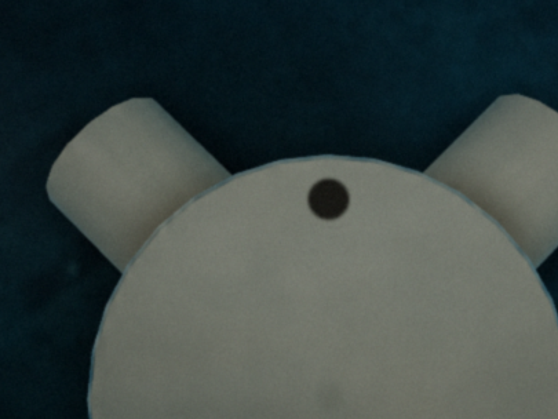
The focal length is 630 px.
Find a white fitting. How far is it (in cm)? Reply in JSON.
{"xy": [221, 385], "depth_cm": 8.6}
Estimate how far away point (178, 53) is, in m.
0.126
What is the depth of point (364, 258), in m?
0.086
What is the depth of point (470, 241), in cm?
8.7
